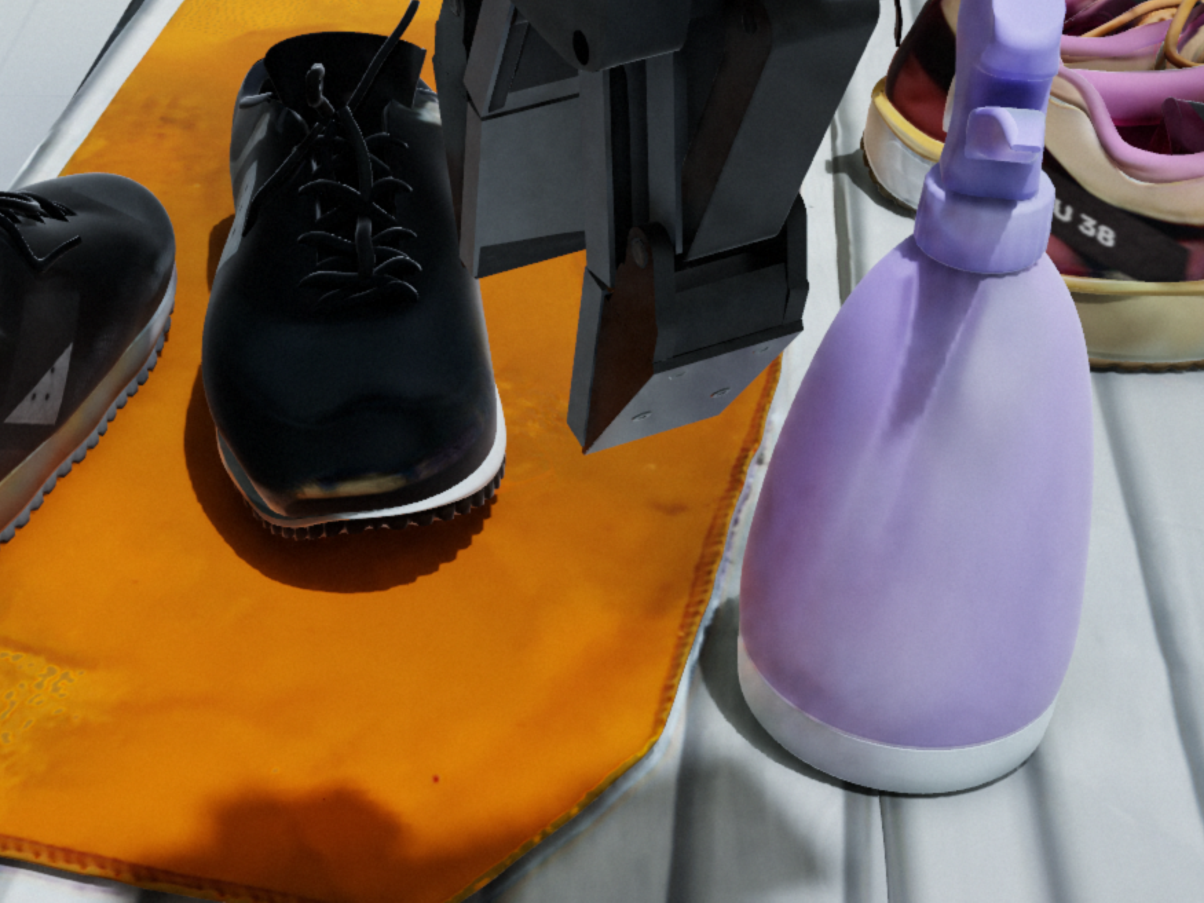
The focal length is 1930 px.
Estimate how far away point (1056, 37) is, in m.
0.40
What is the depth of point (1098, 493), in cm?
59.3
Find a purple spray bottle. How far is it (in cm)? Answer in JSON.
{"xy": [881, 559], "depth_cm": 45.6}
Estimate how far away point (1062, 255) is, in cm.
63.1
